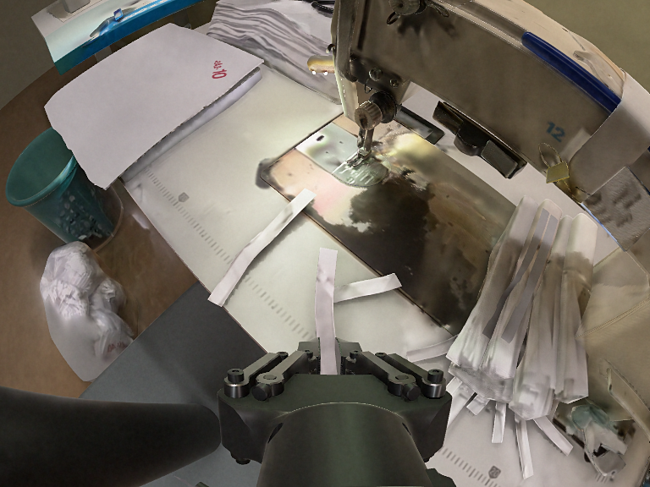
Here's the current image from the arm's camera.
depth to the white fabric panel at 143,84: 38.3 cm
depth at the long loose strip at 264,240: 28.5 cm
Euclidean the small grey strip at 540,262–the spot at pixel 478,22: 20.9 cm
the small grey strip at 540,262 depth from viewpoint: 24.1 cm
